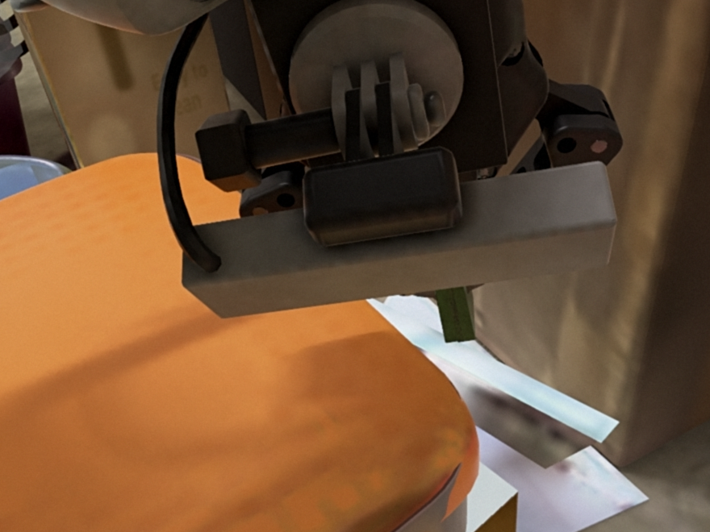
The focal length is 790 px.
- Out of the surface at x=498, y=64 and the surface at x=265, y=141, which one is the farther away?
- the surface at x=498, y=64
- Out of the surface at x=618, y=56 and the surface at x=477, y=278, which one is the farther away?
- the surface at x=618, y=56
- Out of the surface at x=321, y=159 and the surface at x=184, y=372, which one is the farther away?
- the surface at x=184, y=372
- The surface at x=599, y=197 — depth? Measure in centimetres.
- 13.8 cm
